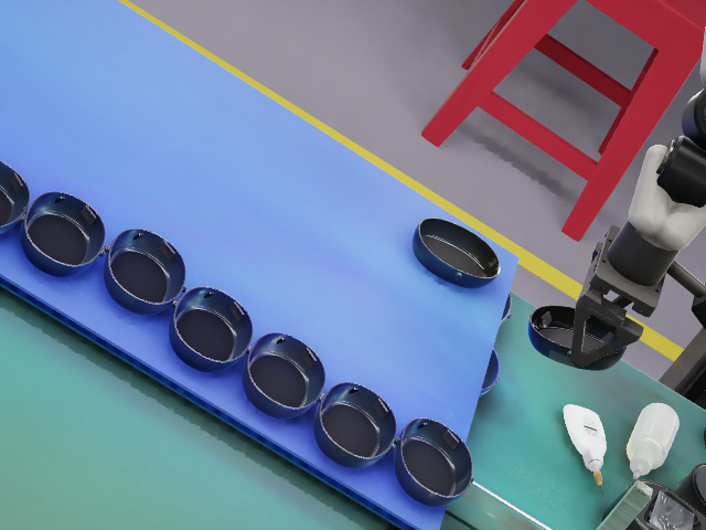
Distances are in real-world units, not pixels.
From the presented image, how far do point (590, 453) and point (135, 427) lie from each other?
514mm

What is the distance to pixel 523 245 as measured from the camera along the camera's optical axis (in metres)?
4.229

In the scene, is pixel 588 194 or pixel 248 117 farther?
pixel 588 194

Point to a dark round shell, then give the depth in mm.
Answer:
(143,283), 2299 mm

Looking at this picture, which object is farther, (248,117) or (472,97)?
(472,97)

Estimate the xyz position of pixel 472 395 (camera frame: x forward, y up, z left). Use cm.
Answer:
(243.4, -12.6, -11.5)

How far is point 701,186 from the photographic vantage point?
7.631ft

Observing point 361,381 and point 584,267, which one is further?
point 584,267

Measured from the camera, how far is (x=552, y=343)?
240.2cm

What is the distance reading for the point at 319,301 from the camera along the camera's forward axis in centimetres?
241.4

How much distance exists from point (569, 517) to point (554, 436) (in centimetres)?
11.0

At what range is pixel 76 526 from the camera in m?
2.071

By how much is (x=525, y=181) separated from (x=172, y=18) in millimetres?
683

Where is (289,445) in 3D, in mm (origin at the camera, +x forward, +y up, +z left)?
(2247, -160, 56)

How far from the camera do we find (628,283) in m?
2.353

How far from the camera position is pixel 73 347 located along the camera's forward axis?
223.2cm

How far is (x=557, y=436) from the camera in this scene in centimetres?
250.7

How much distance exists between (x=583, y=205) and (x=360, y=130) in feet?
1.322
